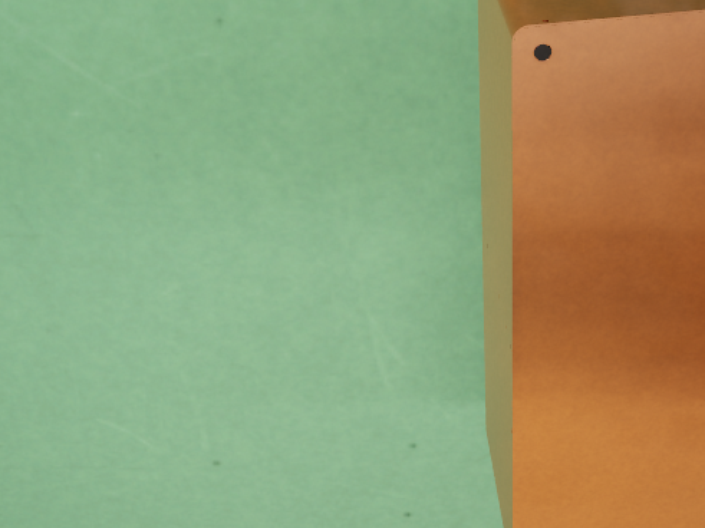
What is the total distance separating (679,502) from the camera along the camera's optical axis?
3.213 ft

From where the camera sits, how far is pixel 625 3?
74.3 centimetres

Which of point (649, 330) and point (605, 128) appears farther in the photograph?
point (649, 330)

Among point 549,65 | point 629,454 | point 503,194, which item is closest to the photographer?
point 549,65

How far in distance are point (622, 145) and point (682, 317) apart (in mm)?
167

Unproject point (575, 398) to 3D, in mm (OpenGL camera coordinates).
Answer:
(184, -111, -909)

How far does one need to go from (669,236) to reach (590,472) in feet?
0.805

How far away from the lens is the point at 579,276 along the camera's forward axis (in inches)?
33.10

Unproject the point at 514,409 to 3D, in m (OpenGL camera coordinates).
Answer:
(0.135, -0.121, -0.915)

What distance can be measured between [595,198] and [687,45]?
0.128m

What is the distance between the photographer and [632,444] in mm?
939

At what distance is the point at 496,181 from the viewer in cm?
89.9

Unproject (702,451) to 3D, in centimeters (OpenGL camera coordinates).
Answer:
(30.0, -16.0, -94.5)

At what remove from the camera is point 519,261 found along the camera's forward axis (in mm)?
832

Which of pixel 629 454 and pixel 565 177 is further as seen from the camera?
pixel 629 454

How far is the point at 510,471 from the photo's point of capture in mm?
972

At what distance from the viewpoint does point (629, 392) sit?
907 millimetres

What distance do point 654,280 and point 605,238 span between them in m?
0.057

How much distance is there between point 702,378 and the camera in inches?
35.41

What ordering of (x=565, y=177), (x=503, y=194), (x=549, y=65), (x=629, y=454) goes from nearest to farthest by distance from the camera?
(x=549, y=65) < (x=565, y=177) < (x=503, y=194) < (x=629, y=454)

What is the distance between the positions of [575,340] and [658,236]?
11.1 cm

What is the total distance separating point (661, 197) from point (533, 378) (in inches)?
7.37

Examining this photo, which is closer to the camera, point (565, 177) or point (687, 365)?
point (565, 177)
